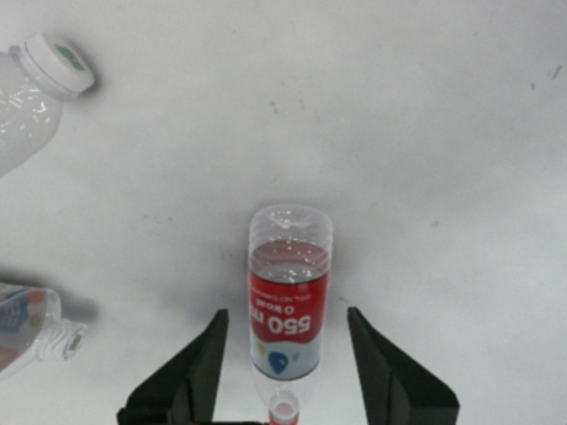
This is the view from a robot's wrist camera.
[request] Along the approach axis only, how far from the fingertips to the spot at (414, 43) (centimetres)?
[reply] 1.1 centimetres.
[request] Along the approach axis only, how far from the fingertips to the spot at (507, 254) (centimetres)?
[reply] 5.0 centimetres.
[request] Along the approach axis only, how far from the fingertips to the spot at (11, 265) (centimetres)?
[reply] 4.1 centimetres.
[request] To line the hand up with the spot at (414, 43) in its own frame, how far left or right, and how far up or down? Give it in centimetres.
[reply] 8.4 centimetres right, then 20.0 centimetres up.
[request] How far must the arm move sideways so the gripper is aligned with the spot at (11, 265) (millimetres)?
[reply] 251 millimetres left.
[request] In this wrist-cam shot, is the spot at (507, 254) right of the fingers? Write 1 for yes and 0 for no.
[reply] 1
